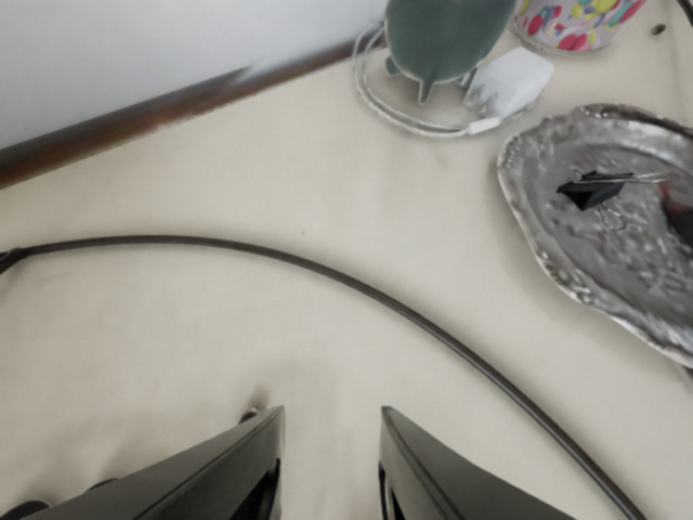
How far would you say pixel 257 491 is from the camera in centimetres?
5.0

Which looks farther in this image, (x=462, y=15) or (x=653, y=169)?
(x=653, y=169)

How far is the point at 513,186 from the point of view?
14.0 cm

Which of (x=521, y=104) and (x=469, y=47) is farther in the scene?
(x=521, y=104)

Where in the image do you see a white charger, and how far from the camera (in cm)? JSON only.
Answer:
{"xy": [498, 90], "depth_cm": 17.0}

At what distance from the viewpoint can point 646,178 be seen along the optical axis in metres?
0.156

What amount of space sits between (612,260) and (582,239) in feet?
0.061

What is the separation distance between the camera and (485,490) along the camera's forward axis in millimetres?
26

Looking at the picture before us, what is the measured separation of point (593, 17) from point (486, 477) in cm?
34.9

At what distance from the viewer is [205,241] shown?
5.56 inches

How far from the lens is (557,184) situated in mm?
153

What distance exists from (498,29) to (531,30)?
5.07 inches

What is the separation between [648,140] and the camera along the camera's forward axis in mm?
163

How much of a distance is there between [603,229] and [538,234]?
5.7cm

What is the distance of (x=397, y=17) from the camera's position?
15.2 centimetres

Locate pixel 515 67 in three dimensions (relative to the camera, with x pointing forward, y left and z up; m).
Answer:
(0.167, -0.127, 0.144)

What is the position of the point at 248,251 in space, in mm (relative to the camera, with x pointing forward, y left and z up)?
(140, 62, 5)

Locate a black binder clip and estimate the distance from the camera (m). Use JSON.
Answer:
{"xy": [589, 187], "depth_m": 0.138}

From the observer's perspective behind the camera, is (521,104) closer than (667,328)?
No
